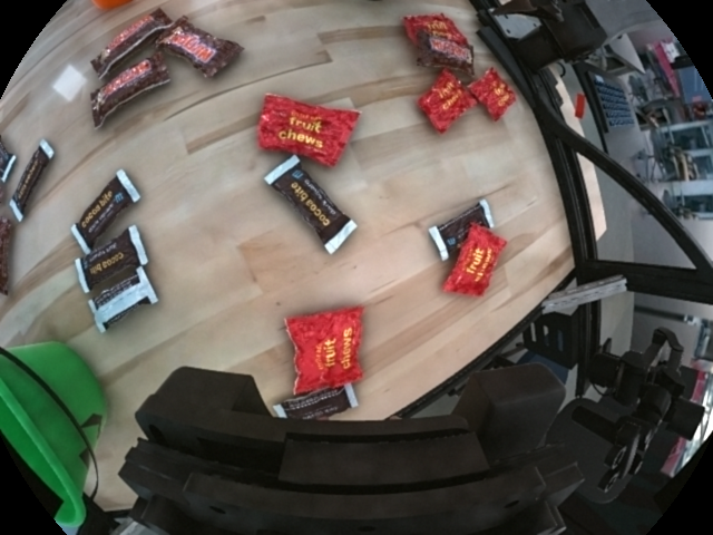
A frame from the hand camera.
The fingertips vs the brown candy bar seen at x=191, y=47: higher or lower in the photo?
lower
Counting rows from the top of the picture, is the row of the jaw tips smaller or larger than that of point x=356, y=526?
smaller
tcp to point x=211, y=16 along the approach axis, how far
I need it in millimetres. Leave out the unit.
130
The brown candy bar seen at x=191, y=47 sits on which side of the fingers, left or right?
left
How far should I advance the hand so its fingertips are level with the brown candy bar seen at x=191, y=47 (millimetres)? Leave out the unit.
98
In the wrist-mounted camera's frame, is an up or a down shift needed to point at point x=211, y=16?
up
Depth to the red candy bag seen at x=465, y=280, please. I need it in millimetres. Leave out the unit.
258
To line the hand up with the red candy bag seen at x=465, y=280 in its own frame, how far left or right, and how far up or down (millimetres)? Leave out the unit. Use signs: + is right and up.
[107, 40]
